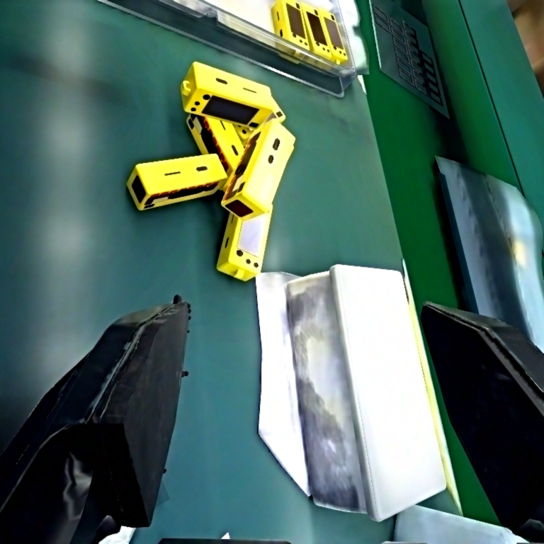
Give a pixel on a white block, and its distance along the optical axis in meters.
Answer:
[366, 416], 0.209 meters

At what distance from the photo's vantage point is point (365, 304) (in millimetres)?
236

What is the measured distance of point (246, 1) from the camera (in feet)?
1.176

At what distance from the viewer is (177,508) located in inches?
7.78

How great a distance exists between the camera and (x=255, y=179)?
20.7 cm

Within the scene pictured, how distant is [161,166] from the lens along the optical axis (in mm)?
224

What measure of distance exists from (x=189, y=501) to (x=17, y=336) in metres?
0.128

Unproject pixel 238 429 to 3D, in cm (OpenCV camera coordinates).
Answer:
(-2.1, 10.1, 23.0)

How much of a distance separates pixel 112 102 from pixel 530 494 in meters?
0.285

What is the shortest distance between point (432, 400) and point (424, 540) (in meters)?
0.124

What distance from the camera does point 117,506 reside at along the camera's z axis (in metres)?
0.062

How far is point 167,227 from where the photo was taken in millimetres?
242

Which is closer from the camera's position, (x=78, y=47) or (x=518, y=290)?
(x=78, y=47)

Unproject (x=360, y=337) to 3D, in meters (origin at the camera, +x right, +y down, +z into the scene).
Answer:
(0.055, 0.041, 0.225)

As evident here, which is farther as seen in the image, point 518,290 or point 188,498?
point 518,290

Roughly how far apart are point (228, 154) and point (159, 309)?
189 millimetres

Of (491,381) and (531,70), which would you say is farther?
(531,70)

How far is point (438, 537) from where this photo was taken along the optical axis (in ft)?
0.811
